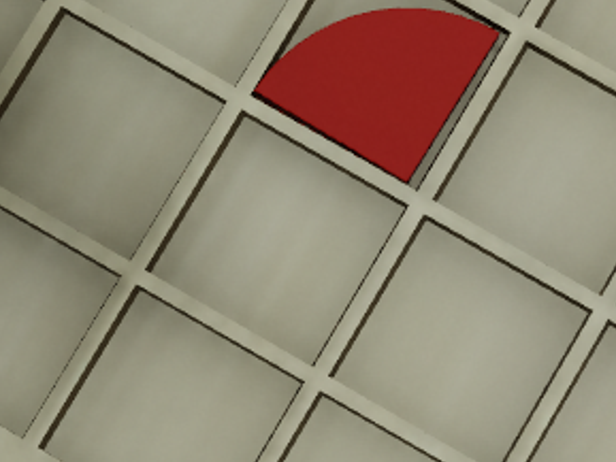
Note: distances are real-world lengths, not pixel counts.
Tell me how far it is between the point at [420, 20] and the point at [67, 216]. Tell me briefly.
approx 2.2 inches
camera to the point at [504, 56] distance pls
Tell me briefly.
Approximately 19.4 inches.
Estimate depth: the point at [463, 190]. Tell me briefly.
Looks like 19.4 inches.
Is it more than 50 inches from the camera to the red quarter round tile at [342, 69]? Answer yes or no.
No.
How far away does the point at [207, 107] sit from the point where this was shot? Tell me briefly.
Around 19.5 inches.
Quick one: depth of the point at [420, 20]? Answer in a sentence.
That's 19.4 inches.
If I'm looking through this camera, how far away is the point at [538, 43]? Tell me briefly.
Around 19.4 inches.
